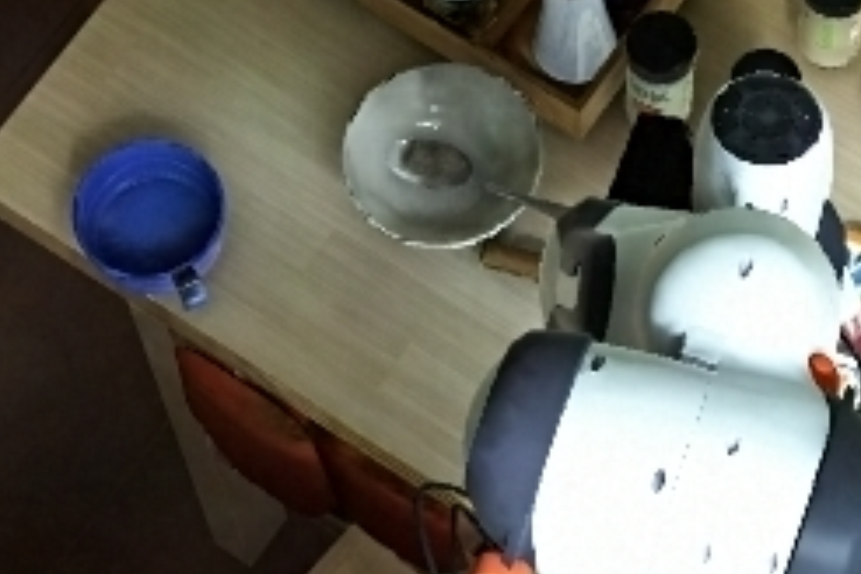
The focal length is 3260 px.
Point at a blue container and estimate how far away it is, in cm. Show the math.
Position in the image: (145, 187)
Edges: (126, 290), (175, 143)
Size in the image = √((175 − 126)² + (290 − 143)²) = 155 px
Actual size ≈ 11.0 cm
Depth = focal length × actual size / size in the image = 3260 × 11.0 / 155 = 231.4 cm
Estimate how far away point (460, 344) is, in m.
2.306
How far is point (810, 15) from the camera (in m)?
2.338
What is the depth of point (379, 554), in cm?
230.2
